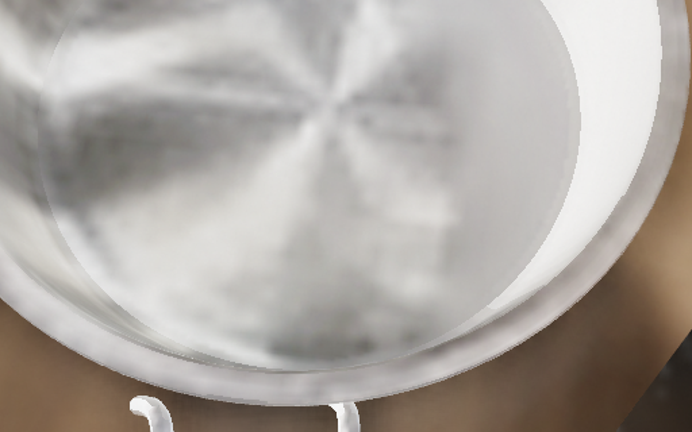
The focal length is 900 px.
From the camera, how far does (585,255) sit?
100mm

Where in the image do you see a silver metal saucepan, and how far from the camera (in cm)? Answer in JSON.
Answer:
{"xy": [169, 166], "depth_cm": 13.2}

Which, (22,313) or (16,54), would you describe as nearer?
(22,313)

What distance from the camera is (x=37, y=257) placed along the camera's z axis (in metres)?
0.111

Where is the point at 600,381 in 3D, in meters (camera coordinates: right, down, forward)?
(0.035, 0.022, 0.120)

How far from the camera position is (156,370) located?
0.094m

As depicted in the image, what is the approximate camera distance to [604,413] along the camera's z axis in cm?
11.9

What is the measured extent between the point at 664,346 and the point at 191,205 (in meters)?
0.069

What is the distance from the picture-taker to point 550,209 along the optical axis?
0.420ft

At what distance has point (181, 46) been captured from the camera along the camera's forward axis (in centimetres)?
14.0

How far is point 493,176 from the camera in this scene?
13.1cm

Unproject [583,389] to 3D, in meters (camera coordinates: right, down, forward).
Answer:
(0.032, 0.023, 0.120)

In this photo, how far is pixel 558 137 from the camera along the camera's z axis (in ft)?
0.438

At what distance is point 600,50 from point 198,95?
60 millimetres

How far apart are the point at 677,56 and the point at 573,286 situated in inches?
1.31

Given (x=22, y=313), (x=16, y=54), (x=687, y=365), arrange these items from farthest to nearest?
1. (x=16, y=54)
2. (x=22, y=313)
3. (x=687, y=365)

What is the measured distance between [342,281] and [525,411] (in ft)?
0.099
